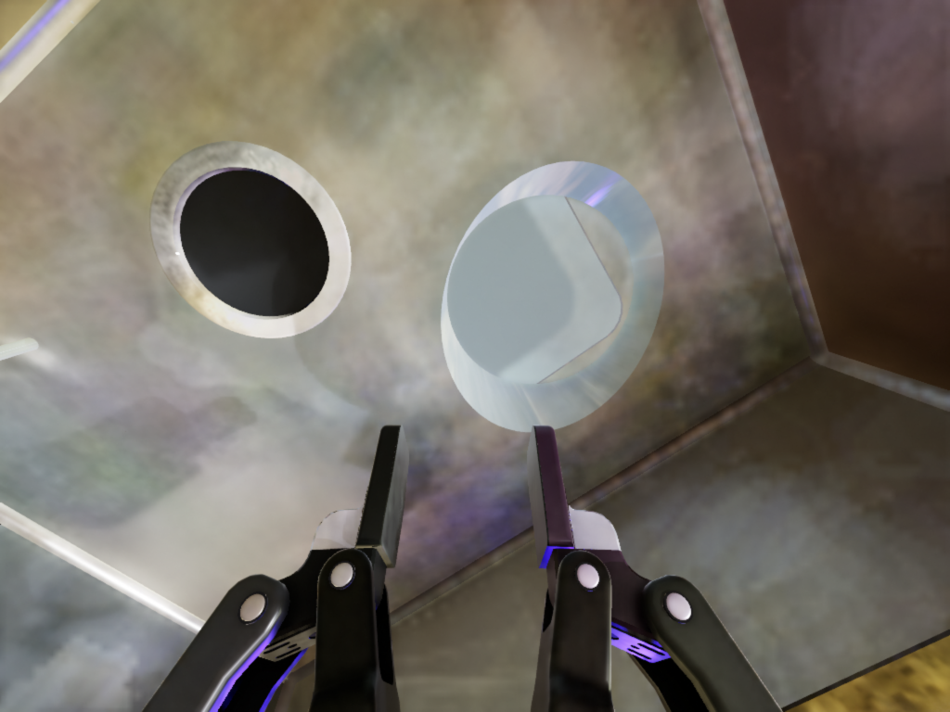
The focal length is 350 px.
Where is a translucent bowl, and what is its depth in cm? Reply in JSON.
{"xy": [525, 321], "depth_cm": 22.2}
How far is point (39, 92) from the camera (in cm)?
16.1
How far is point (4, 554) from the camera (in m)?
0.22
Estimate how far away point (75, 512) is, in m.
0.24
